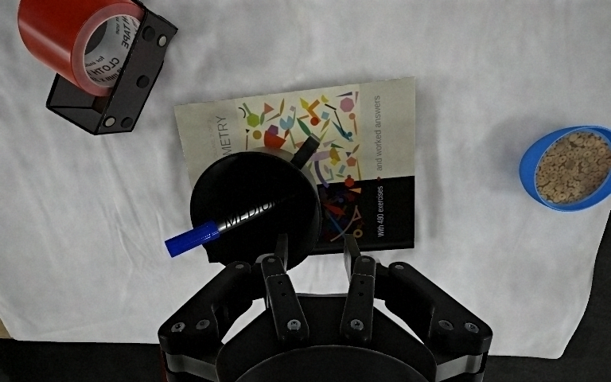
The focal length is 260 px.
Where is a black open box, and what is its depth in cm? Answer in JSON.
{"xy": [126, 94], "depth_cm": 29.7}
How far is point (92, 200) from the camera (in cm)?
37.7
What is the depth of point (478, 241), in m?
0.37
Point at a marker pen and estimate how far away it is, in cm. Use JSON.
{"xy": [225, 225], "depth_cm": 25.1}
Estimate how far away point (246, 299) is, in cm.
15.1
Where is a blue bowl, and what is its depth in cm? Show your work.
Pixel: (566, 159)
Opposite edges: (564, 128), (564, 211)
Size in the image = 211 − 128 = 83 px
Physical size ≈ 9.9 cm
Distance = focal length × physical size / size in the image = 260 × 9.9 / 83 = 31.0 cm
